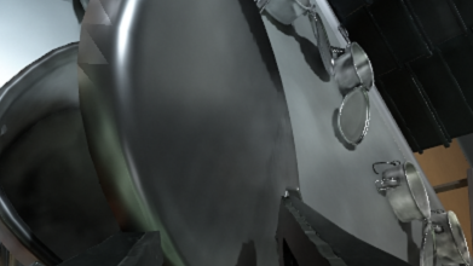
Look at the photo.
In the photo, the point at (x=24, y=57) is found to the left of the gripper.
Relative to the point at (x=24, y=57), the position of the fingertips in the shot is lower.
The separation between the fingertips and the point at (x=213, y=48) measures 5.0 centimetres.
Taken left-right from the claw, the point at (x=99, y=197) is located 7.8 centimetres left.
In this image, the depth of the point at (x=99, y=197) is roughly 18.1 centimetres.
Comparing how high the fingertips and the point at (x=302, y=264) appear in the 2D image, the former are higher.
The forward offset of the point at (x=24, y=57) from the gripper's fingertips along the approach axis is 25.8 centimetres.
